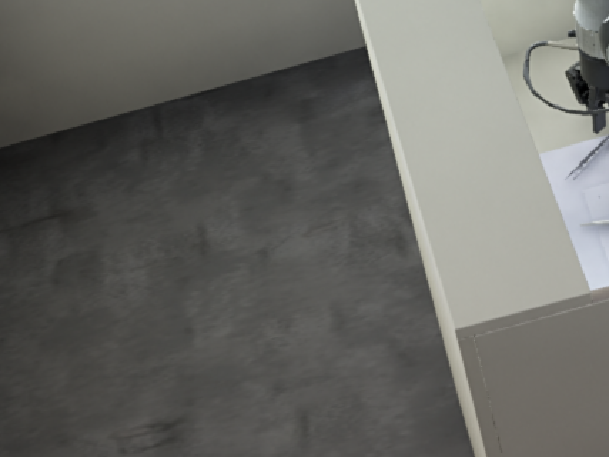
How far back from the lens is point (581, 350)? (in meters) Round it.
1.7

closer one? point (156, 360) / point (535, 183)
point (535, 183)

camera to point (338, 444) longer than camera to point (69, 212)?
No

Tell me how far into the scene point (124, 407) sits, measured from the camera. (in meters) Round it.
3.3

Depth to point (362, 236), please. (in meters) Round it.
3.5

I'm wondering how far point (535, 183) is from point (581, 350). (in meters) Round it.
0.2

